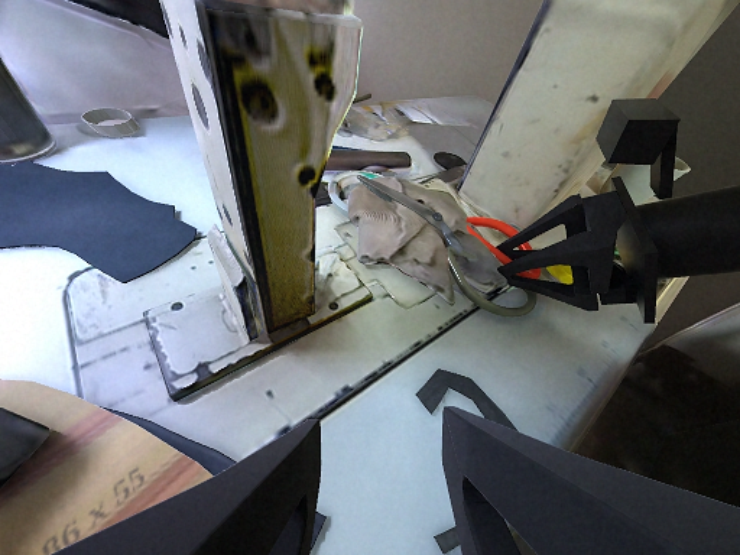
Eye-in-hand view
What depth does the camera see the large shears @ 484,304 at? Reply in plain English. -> Depth: 0.233 metres.
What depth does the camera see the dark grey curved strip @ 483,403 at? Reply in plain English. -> Depth: 0.191 metres.
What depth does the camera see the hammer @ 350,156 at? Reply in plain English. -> Depth: 0.335 metres.
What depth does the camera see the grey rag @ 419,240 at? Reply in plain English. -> Depth: 0.246 metres.
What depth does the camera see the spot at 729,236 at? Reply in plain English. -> Depth: 0.170 metres.
